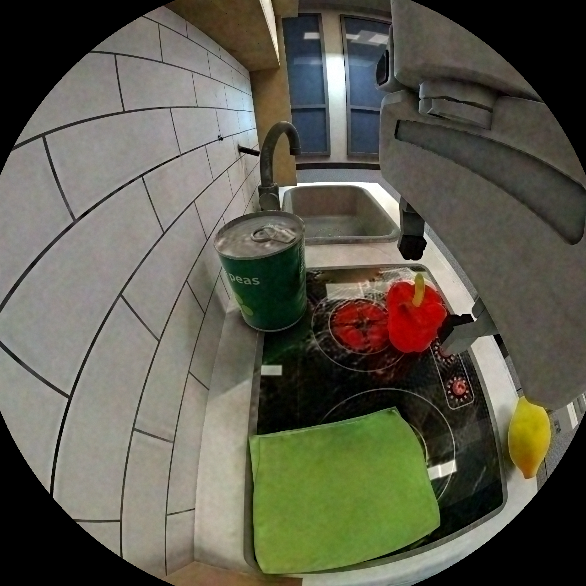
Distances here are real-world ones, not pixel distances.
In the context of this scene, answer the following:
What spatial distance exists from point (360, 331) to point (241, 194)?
0.232m

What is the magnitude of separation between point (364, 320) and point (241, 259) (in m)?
0.119

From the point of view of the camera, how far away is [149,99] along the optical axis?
68mm

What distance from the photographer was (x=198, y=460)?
112 mm

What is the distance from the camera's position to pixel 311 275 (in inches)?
9.14

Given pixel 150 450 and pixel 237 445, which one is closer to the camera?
pixel 150 450

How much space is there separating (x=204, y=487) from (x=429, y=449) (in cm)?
15.6

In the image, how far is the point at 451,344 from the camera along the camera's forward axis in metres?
0.086

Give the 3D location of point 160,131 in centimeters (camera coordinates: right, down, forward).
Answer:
(-8.0, -9.8, 8.9)

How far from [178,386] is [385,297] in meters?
0.192

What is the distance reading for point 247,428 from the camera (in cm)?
12.9

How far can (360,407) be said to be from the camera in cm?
13.3

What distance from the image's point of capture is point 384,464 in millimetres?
90

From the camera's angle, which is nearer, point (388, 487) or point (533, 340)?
point (533, 340)

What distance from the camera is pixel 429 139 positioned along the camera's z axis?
3.13 inches

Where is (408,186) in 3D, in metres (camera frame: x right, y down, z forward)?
(0.072, -0.067, 0.111)

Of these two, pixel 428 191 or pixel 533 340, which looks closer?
pixel 533 340
